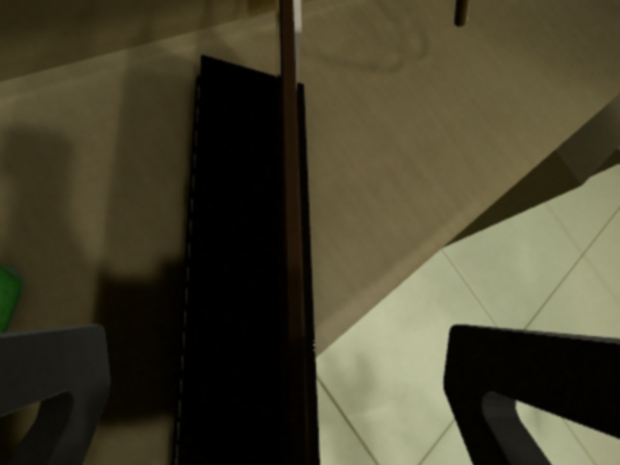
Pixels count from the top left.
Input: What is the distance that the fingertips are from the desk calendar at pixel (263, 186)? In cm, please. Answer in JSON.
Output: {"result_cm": 17.5}
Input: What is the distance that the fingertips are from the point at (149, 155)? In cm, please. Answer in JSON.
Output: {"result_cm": 20.0}
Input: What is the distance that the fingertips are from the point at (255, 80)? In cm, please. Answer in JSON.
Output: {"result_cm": 23.1}
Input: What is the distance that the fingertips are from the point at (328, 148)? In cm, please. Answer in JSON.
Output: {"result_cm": 24.8}
